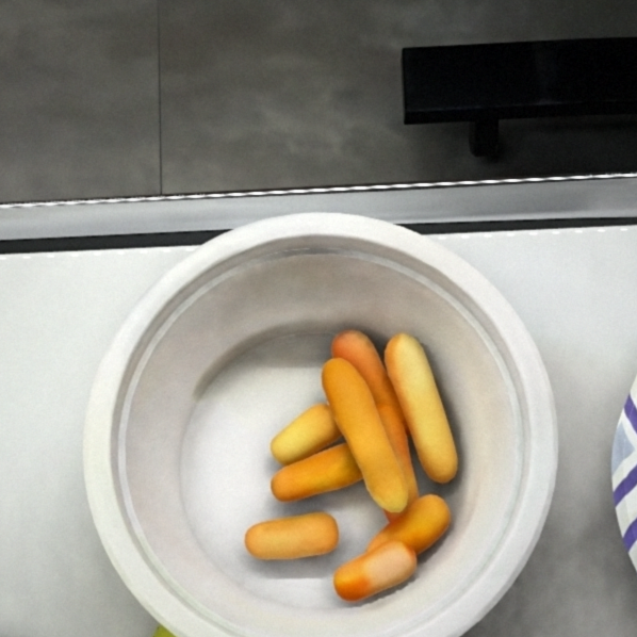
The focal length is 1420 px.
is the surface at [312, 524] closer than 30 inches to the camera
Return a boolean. True
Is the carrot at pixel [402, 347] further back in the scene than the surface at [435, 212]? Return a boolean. False
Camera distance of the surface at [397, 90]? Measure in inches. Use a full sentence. Along the camera's viewing axis, the surface at [397, 90] is 59.2 inches out.
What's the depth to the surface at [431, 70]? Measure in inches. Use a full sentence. In this image, the depth of the surface at [431, 70] is roughly 54.1 inches.
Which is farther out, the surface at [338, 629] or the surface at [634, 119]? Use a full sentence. Given the surface at [338, 629] and the surface at [634, 119], the farther one from the lens is the surface at [634, 119].
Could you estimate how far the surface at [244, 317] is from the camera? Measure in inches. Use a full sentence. From where the picture was taken, the surface at [244, 317] is about 20.2 inches away.
